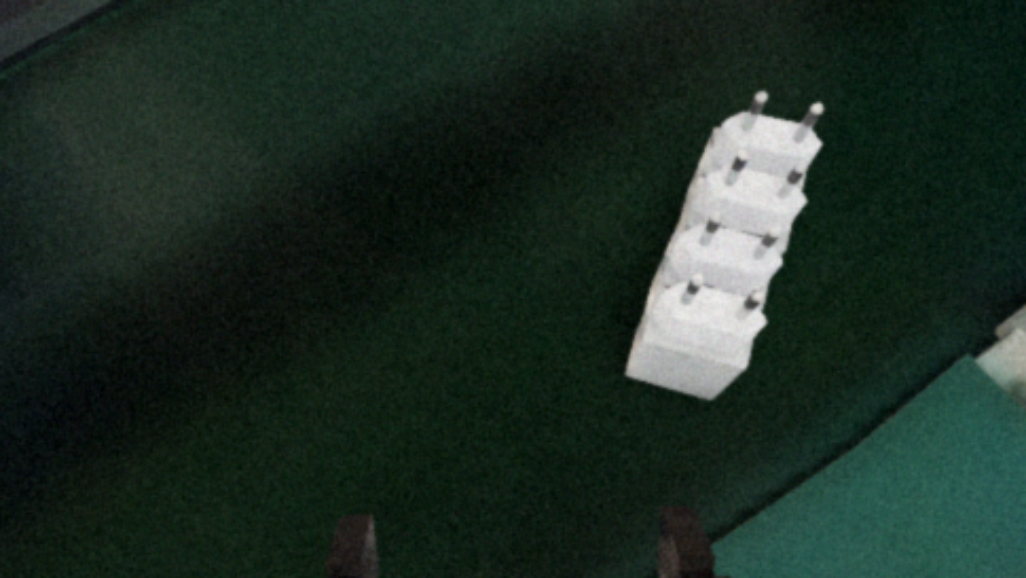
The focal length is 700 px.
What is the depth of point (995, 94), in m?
0.323
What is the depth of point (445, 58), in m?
0.356
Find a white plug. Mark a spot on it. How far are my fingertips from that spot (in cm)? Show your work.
Where the fingertips would meet: at (516, 546), depth ≈ 17.0 cm
White plug: at (675, 344), depth ≈ 24.7 cm
Forward = object depth - fingertip depth = 24.7 - 17.0 = 7.7 cm
Right of the fingertips ≈ 6.2 cm
Down from the fingertips ≈ -4.8 cm
Straight-line distance = √(forward² + right² + down²) = √(7.7² + 6.2² + (-4.8)²) = 11.0 cm
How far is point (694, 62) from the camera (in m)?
0.342
